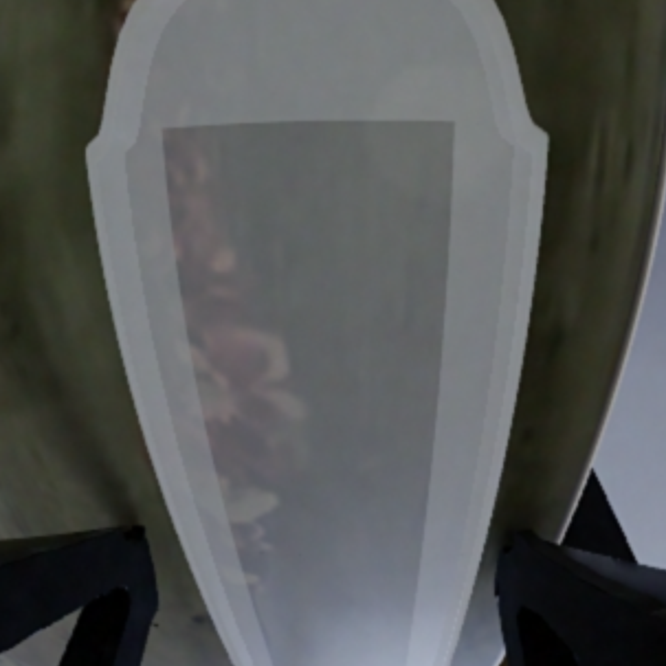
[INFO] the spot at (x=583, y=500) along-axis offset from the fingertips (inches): 8.9
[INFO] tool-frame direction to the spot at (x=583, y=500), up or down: down
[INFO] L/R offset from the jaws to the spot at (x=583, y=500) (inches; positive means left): -6.2
